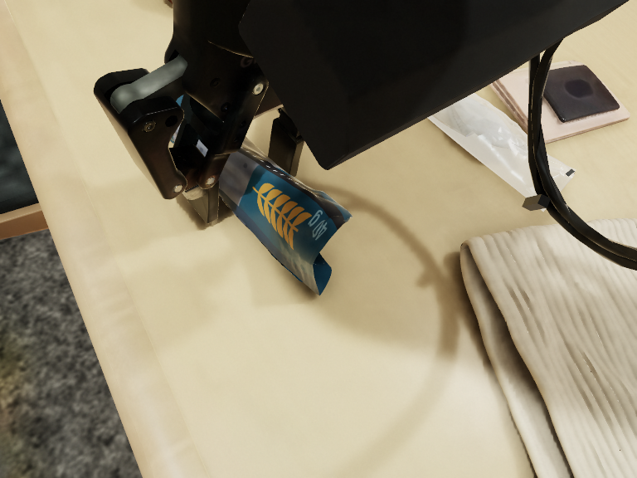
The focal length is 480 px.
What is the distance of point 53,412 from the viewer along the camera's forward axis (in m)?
0.488

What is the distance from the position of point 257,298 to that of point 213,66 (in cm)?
12.7

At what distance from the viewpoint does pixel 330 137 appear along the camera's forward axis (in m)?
0.105

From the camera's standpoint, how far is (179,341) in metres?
0.244

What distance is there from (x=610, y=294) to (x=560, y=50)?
271mm

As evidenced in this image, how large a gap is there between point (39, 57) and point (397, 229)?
264 millimetres

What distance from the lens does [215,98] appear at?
20.0cm

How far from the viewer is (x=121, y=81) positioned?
183mm

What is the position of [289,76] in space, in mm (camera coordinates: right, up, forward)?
(-7, 36, 107)

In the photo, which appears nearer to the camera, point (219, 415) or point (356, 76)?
point (356, 76)

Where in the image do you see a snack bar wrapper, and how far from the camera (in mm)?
(278, 223), 263 mm

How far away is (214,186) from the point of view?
9.85 inches

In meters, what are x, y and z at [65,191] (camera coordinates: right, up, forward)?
(-0.144, 0.027, 0.274)

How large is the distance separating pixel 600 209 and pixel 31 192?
631 mm

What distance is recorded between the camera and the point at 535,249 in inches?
11.86

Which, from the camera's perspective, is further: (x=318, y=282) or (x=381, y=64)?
(x=318, y=282)

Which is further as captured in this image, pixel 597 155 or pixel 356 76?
pixel 597 155

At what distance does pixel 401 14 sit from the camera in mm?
105
